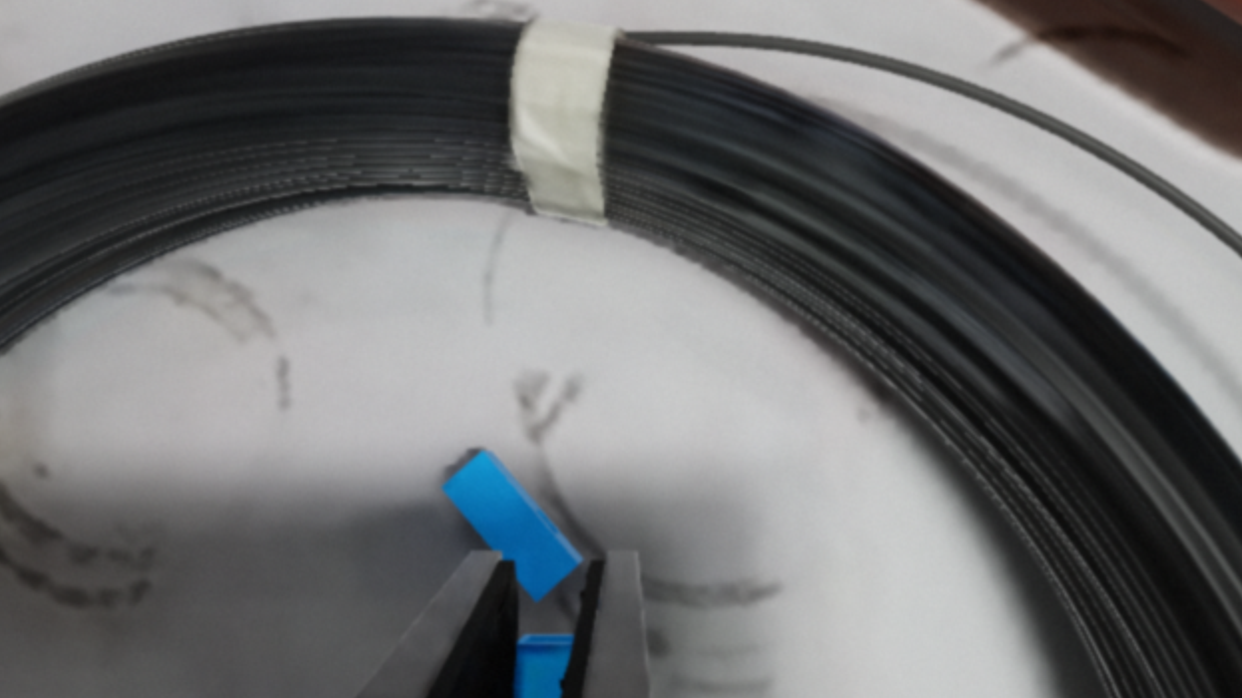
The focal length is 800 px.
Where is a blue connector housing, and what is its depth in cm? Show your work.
Pixel: (497, 515)
Edge pixels: (464, 466), (559, 580)
Size in pixels = √((559 − 464)² + (580 − 466)²) = 148 px
True size ≈ 2.6 cm
Distance = focal length × true size / size in pixels = 800 × 2.6 / 148 = 14.1 cm
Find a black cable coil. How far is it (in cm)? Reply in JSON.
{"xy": [1049, 381], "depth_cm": 10.8}
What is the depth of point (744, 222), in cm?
12.3
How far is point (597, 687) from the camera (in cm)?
7.2
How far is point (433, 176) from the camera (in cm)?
14.0
